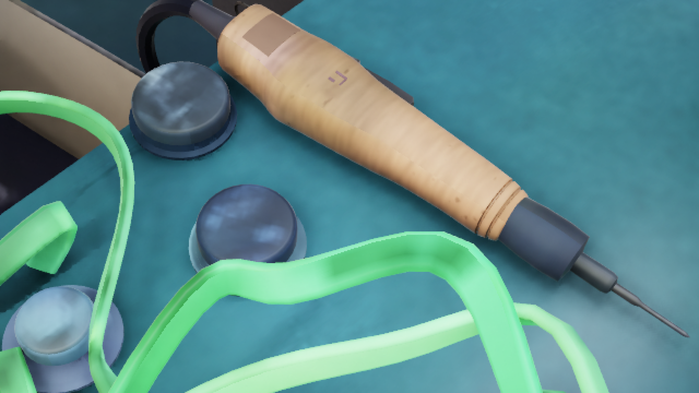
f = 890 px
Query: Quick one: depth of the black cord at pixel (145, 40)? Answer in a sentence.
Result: Looking through the camera, the black cord at pixel (145, 40) is about 54.4 cm away.
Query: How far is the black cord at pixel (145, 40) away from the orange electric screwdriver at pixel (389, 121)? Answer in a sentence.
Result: A string stretched from the black cord at pixel (145, 40) to the orange electric screwdriver at pixel (389, 121) would measure 19.3 cm.
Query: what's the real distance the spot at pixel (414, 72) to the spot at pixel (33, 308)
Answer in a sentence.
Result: The vector from the spot at pixel (414, 72) to the spot at pixel (33, 308) has a length of 23.8 cm.
